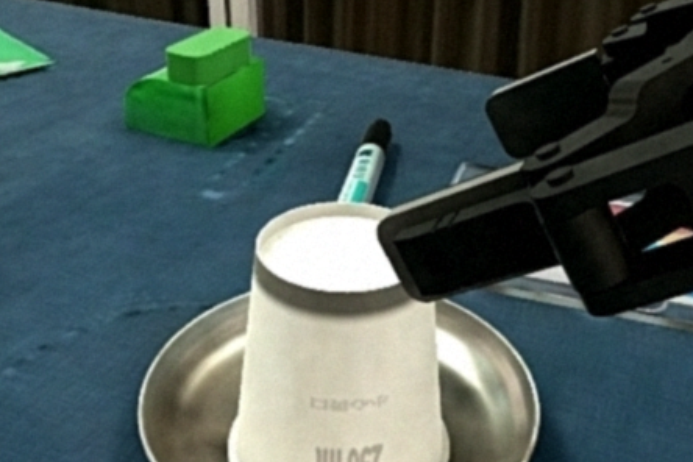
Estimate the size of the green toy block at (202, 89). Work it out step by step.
Real span ≈ 9.1 cm
Opposite edges: (132, 129), (259, 57)
Apparent span = √((259 - 132)² + (129 - 57)²) = 146 px
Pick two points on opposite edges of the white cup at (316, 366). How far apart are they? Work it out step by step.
Real span ≈ 6.0 cm
Opposite edges: (243, 366), (438, 366)
Apparent span = 438 - 243 = 195 px
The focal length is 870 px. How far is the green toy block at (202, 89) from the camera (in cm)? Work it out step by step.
Distance = focal length · real span / apparent span = 870 · 9.1 / 146 = 54.2 cm
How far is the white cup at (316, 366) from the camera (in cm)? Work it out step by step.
Distance = focal length · real span / apparent span = 870 · 6.0 / 195 = 26.8 cm
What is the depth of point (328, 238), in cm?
27.6
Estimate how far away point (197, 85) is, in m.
0.51
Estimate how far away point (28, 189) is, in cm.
46.4
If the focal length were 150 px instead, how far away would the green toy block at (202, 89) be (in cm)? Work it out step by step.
Distance = focal length · real span / apparent span = 150 · 9.1 / 146 = 9.3 cm
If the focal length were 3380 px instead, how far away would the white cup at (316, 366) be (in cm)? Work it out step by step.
Distance = focal length · real span / apparent span = 3380 · 6.0 / 195 = 104.0 cm
